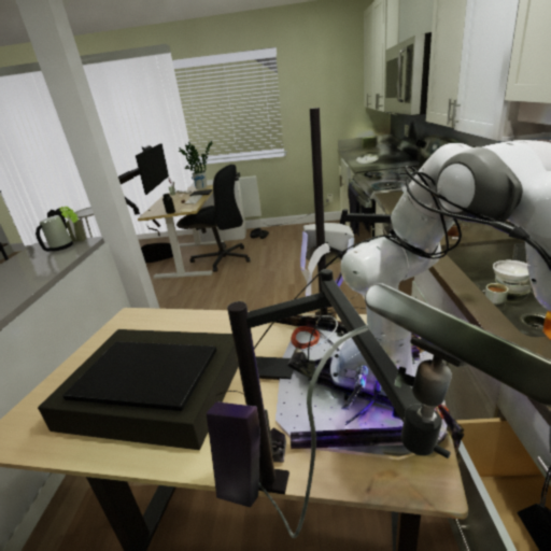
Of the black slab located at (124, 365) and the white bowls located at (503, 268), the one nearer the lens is the black slab.
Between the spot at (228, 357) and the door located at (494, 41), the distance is 1.67m.
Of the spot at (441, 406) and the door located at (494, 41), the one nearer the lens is the spot at (441, 406).
